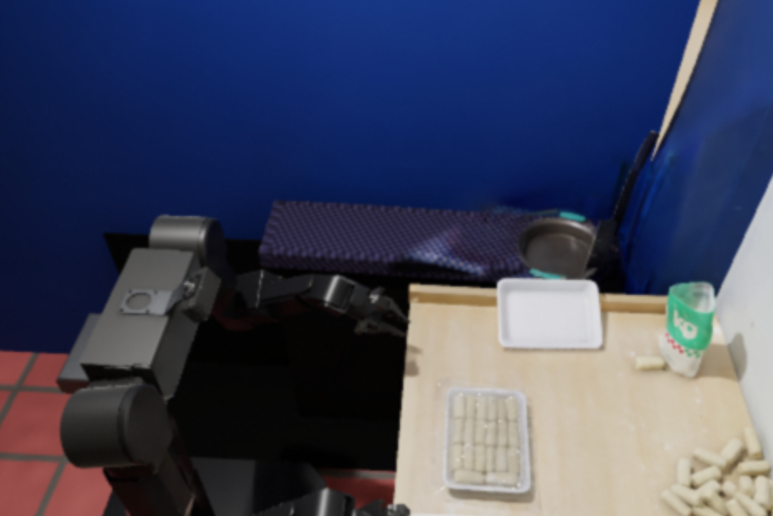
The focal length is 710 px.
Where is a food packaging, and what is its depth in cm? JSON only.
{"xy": [479, 431], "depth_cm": 145.4}
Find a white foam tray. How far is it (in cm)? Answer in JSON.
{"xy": [526, 300], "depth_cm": 170.3}
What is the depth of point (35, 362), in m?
2.616
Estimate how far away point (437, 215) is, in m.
2.039
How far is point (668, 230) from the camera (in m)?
1.835
